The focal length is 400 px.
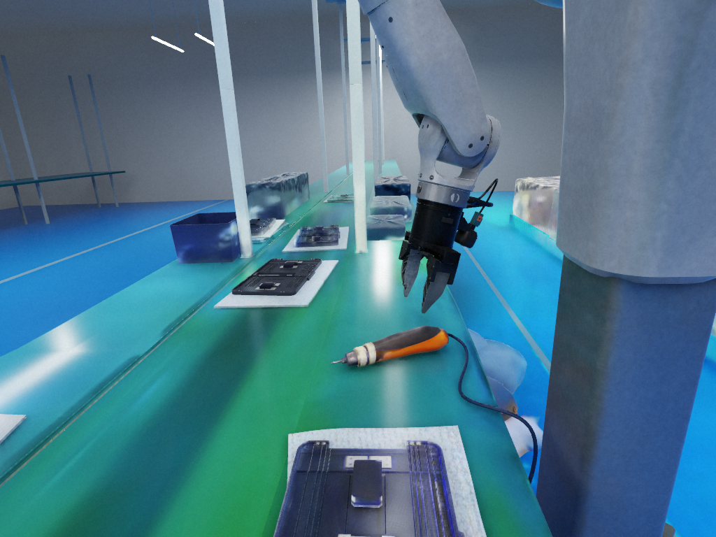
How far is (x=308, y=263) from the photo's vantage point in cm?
118.0

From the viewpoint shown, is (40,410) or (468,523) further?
(40,410)

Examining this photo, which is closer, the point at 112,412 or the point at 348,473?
the point at 348,473

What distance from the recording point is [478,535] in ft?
1.166

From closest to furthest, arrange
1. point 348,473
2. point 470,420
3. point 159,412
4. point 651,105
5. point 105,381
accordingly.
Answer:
point 651,105 < point 348,473 < point 470,420 < point 159,412 < point 105,381

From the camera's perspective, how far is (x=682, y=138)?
31.0cm

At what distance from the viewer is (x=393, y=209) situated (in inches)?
69.16

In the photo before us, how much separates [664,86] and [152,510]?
585mm

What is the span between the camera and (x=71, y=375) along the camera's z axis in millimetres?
650

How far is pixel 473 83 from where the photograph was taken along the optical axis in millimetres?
505

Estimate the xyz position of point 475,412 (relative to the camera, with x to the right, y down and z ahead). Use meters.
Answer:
(0.152, 0.186, 0.524)

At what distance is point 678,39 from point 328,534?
47.8 centimetres

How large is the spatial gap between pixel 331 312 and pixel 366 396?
311 mm

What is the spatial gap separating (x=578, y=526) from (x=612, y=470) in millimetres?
85

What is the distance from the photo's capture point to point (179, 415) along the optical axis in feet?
1.792

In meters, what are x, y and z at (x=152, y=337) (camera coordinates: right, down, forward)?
(-0.392, 0.131, 0.772)

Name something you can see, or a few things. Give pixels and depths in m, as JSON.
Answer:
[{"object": "dark blue bin", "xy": [208, 228], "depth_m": 1.222}, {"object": "dark cord", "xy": [532, 473], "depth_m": 0.508}, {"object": "white mat", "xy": [310, 287], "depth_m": 1.004}]

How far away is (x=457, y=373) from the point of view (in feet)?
2.012
